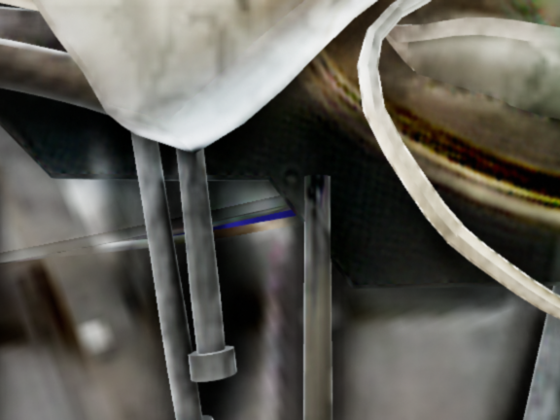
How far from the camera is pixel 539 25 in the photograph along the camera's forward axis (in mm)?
75

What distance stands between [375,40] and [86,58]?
3.8 centimetres

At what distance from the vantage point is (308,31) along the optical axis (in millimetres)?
71

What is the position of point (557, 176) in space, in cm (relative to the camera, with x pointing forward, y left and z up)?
(7.8, -4.7, 0.6)

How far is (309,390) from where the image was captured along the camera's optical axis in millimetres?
77

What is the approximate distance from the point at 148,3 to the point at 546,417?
86 mm

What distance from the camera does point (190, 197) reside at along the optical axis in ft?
0.266

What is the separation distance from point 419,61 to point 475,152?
0.019 meters

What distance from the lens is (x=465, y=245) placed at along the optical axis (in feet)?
0.208

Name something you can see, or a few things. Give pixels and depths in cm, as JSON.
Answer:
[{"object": "thin beige cord", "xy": [368, 97], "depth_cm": 6.4}, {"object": "thin rod", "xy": [322, 398], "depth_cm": 7.7}]

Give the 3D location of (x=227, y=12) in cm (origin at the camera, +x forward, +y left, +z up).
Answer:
(6.6, 0.7, 2.8)

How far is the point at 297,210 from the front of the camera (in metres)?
0.082

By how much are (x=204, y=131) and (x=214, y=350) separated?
3.6 cm

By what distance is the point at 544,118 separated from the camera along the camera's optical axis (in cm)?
8.0

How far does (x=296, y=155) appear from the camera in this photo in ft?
0.272
